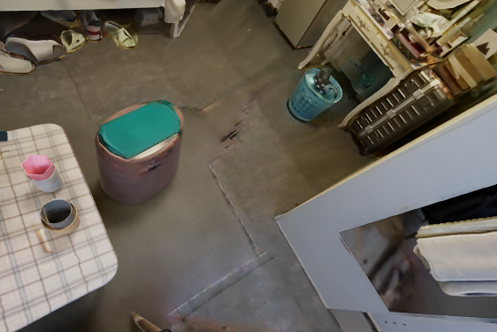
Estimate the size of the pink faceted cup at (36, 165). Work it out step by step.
Actual span ≈ 8.1 cm
Opposite edges: (30, 155), (45, 179)
Apparent span = √((45 − 30)² + (179 − 155)²) = 28 px
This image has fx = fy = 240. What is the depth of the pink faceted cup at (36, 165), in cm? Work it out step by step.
Depth = focal length × actual span / apparent span = 240 × 8.1 / 28 = 69.4 cm
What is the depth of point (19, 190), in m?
0.772
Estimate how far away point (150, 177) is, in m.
1.170
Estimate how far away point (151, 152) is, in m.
1.029
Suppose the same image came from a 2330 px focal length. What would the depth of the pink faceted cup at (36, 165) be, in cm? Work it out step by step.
Depth = focal length × actual span / apparent span = 2330 × 8.1 / 28 = 674.0 cm
